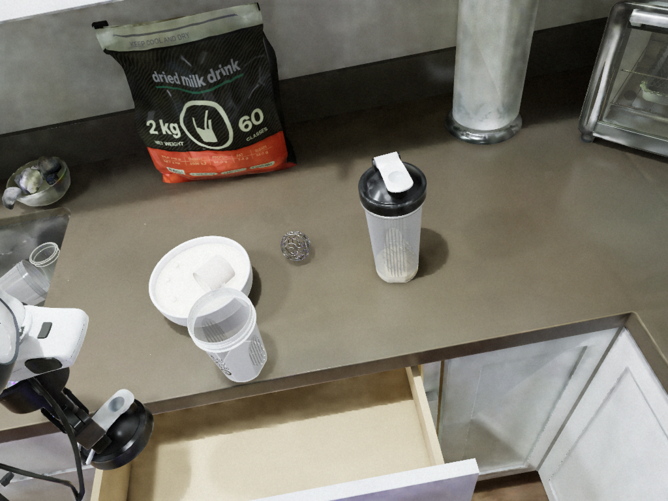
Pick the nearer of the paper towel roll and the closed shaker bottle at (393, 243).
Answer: The closed shaker bottle
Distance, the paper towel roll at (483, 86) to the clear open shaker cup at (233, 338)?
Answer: ~65.5 centimetres
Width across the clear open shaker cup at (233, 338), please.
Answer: ~8.5 centimetres
